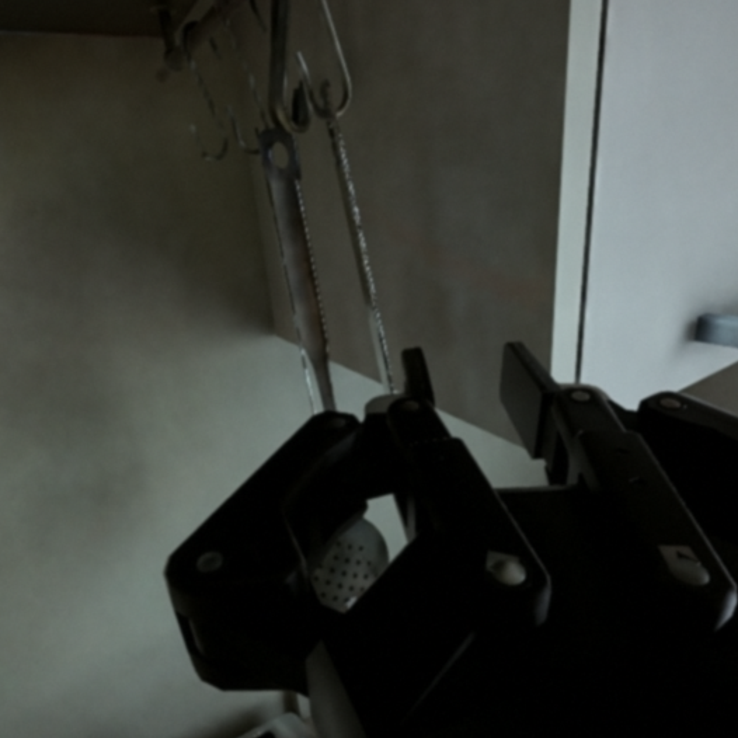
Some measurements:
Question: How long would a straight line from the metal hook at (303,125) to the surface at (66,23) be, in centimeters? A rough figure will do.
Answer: 24

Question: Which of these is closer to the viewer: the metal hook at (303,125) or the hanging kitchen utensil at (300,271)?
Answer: metal hook

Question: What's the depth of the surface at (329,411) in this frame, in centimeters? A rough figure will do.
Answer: 13

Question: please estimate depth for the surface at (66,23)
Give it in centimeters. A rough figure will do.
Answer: 35

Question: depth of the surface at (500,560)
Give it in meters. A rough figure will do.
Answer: 0.08

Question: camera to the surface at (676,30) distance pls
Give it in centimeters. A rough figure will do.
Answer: 23

